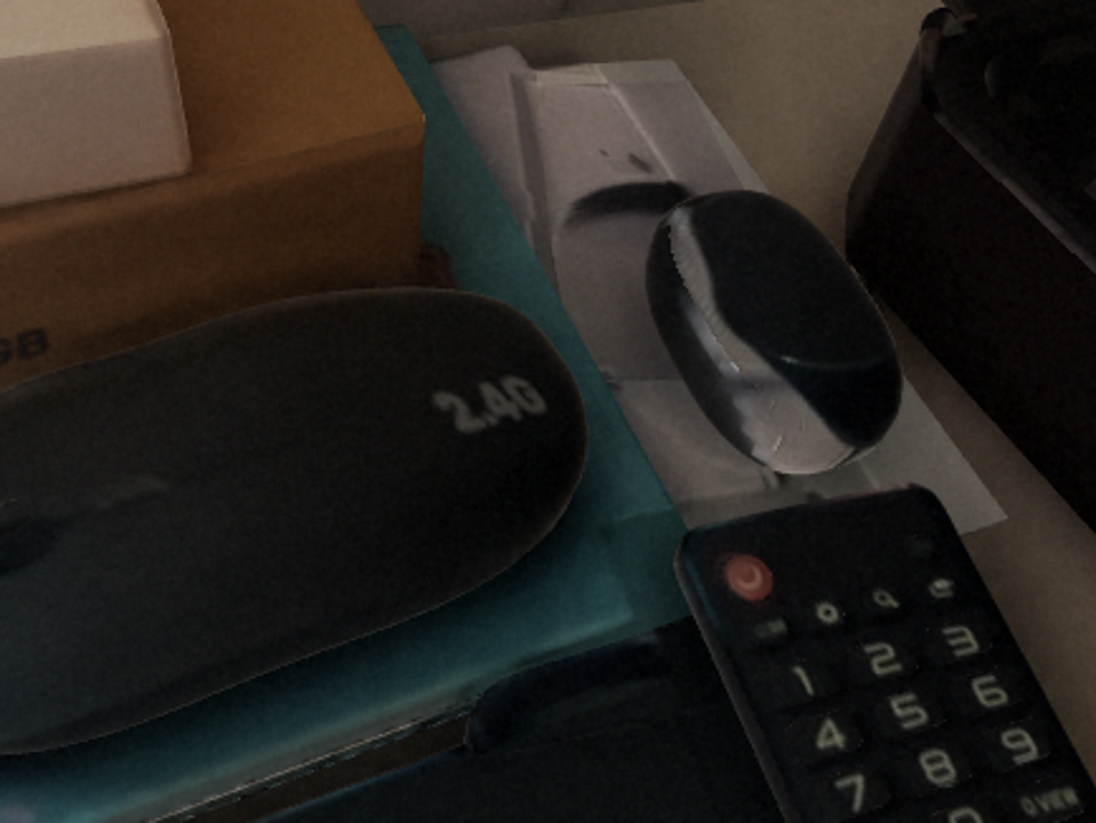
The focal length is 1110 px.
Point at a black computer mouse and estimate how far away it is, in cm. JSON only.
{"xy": [297, 474], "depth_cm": 14.6}
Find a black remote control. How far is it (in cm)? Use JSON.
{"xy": [980, 819], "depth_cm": 15.6}
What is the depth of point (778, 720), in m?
0.160
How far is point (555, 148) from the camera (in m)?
0.252
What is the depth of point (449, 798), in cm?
15.8
